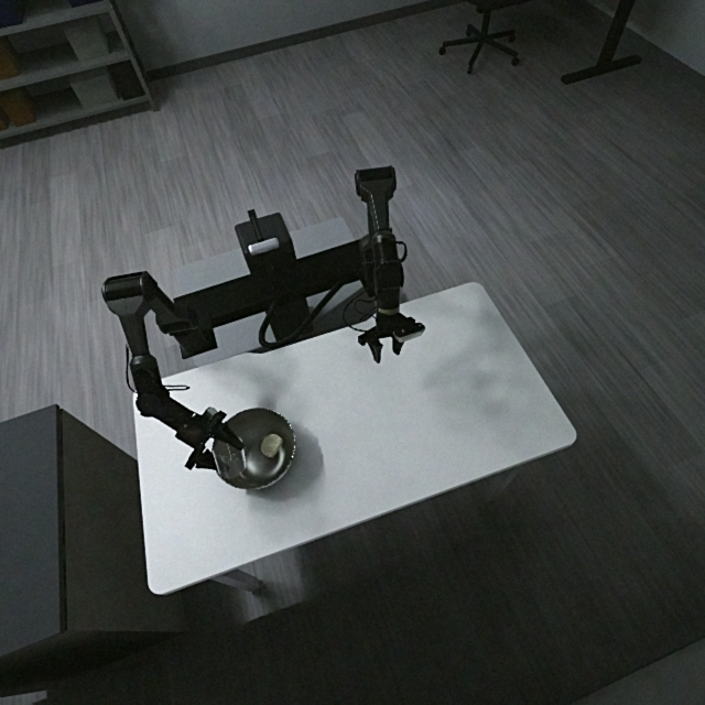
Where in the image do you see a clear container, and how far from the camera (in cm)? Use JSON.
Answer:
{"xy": [227, 457], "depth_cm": 101.3}

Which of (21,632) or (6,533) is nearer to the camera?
(21,632)

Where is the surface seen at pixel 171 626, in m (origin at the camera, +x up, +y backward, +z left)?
(-0.951, -1.587, 0.630)

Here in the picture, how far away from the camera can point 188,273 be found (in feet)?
7.24

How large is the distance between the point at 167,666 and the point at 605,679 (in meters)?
1.50

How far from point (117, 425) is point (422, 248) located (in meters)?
1.84

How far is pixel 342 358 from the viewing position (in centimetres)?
140.4

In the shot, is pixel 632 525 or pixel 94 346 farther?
pixel 94 346

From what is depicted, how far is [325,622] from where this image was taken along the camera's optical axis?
1.68 m

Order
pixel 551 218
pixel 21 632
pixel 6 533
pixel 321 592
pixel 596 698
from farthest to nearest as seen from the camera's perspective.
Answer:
pixel 551 218
pixel 321 592
pixel 596 698
pixel 6 533
pixel 21 632

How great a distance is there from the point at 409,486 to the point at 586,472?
1.10 m

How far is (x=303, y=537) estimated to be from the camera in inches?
44.81

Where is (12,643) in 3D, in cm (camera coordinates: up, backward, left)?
(-66.3, -104.0, 77.4)

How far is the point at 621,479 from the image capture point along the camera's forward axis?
73.81 inches

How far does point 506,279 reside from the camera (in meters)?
2.46

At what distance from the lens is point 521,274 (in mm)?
2473

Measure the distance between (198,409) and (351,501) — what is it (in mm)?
529

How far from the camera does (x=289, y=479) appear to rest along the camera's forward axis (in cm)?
121.7
